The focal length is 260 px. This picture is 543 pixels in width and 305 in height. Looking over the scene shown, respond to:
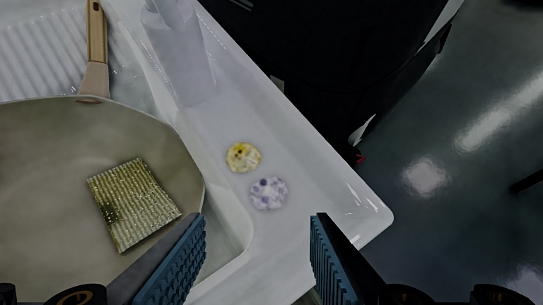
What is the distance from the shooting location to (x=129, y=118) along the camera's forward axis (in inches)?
16.68

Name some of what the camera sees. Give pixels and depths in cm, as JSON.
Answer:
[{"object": "yellow-green scrubber", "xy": [124, 198], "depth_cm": 39.4}, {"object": "white tap", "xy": [191, 61], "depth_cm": 26.6}]

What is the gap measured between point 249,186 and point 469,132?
914 mm

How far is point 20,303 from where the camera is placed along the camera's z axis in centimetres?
5.8

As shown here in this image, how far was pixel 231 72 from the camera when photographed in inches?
13.02

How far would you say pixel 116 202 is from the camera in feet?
1.270

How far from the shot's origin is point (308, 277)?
0.209 m

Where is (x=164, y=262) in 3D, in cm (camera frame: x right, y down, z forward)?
(-3.3, 3.4, 7.9)

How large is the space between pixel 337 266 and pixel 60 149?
474mm

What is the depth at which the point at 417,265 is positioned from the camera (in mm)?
671

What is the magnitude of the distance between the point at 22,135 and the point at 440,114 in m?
1.088

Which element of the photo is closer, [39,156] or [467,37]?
[39,156]

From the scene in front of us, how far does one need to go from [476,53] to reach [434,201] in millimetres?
712

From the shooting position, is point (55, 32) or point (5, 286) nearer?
point (5, 286)

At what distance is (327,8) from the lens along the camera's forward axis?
1.442ft

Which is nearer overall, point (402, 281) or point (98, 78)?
point (98, 78)

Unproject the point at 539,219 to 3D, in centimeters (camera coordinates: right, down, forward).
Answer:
(75.5, 19.0, 72.5)

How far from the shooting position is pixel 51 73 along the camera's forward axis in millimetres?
441
